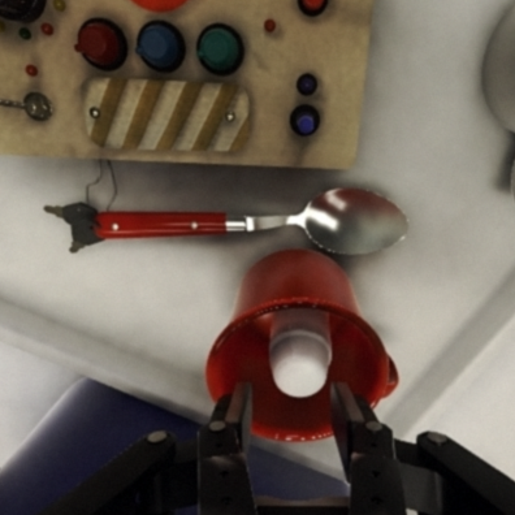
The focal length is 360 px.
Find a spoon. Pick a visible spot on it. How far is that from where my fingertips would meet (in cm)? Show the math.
Where the fingertips would meet: at (290, 404), depth ≈ 16.5 cm
Spoon: at (377, 216), depth ≈ 21.4 cm
Ahead = object depth − fingertip depth = 21.4 − 16.5 = 4.9 cm
Right of the fingertips ≈ 5.3 cm
Down from the fingertips ≈ -8.8 cm
Total distance = √(ahead² + right² + down²) = √(4.9² + 5.3² + (-8.8)²) = 11.4 cm
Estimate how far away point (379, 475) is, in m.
0.091
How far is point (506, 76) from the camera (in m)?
0.177
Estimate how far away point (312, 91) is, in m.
0.176
